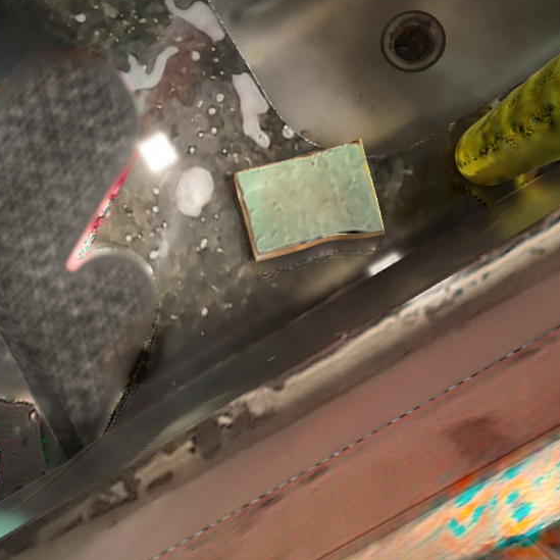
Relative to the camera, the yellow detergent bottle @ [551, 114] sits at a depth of 160 millimetres.
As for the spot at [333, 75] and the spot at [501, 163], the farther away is the spot at [333, 75].
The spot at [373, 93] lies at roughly 393 millimetres from the camera.
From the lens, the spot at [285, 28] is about 388 millimetres away.
